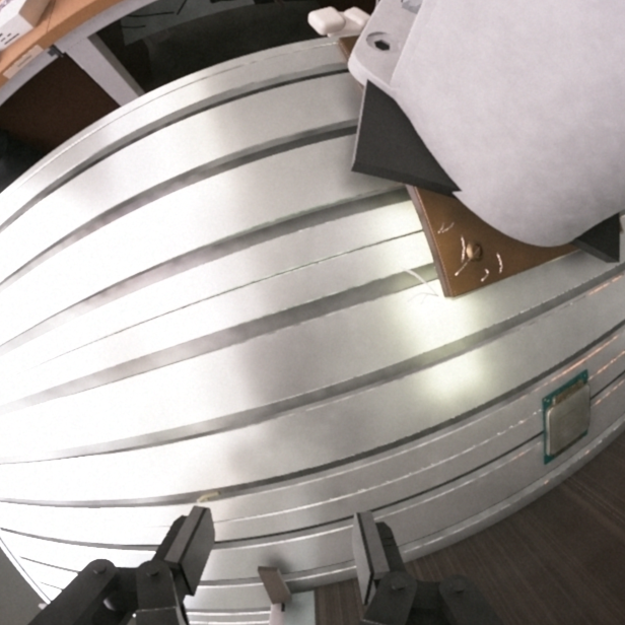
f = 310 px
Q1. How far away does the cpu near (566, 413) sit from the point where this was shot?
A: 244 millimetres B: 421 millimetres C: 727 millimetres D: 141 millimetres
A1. D

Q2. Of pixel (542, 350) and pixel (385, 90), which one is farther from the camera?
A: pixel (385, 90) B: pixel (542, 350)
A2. B

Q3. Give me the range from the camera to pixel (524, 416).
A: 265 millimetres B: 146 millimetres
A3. B

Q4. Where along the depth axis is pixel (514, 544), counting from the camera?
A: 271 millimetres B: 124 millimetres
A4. B

